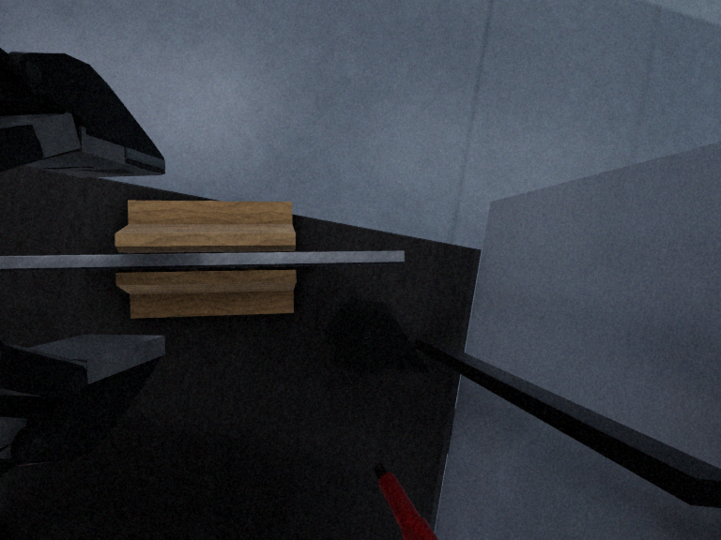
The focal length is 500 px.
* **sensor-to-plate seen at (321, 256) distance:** 17.5cm.
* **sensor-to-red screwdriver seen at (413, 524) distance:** 15.7cm.
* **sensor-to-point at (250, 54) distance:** 118.8cm.
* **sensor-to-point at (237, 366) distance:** 36.3cm.
